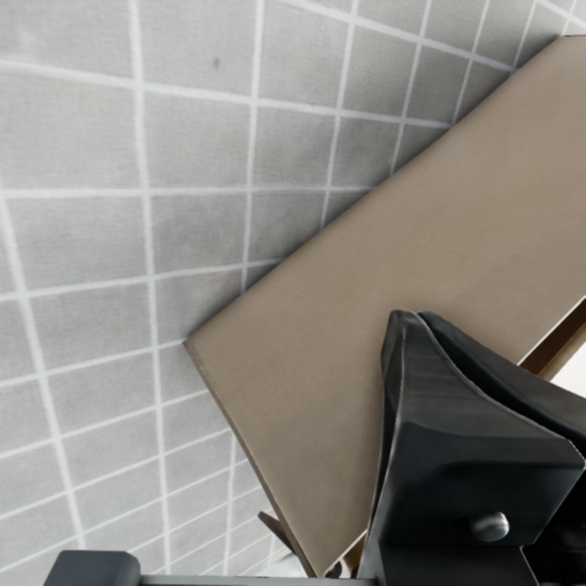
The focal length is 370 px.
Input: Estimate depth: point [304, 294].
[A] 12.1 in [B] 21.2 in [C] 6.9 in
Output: [C]
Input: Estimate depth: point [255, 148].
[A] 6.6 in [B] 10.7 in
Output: [A]
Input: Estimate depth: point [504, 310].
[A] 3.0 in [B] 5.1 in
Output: [B]
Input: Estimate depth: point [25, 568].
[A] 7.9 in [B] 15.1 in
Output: [A]
